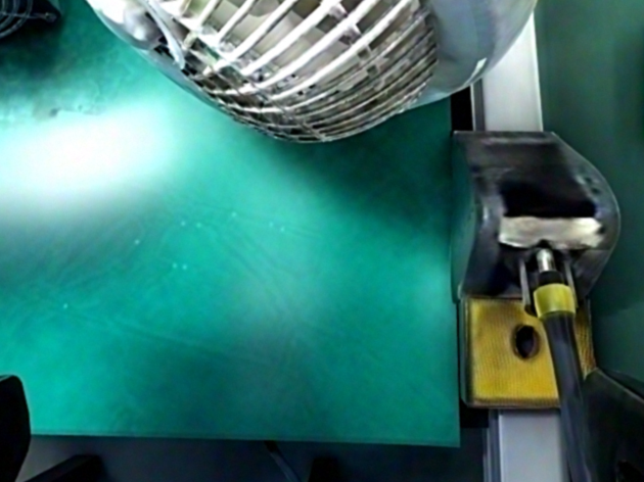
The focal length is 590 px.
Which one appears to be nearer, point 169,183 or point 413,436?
point 413,436

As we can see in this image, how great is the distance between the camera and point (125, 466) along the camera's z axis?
1.135 meters

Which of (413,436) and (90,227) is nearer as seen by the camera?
(413,436)

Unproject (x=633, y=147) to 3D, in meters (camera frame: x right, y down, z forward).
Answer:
(0.223, -0.067, 0.407)

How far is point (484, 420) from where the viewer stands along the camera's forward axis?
1.342ft

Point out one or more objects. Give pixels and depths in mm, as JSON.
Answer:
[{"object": "soldering iron stand", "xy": [509, 197], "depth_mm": 328}, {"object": "soldering iron cord", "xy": [284, 466], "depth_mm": 440}]

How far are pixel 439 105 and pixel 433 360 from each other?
17.5 cm

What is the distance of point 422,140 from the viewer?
40.7 cm

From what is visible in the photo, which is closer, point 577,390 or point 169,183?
point 577,390

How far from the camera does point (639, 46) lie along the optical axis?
415mm

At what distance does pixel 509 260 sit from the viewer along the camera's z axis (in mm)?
332

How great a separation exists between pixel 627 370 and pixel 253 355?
0.250 metres

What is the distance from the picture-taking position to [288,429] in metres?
0.394

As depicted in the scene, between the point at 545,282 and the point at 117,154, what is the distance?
0.298 metres

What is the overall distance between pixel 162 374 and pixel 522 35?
13.49 inches

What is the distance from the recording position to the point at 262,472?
112.1cm

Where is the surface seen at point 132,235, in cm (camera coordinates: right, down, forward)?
(-13.0, -0.5, 41.4)

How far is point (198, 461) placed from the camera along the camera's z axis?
1129mm
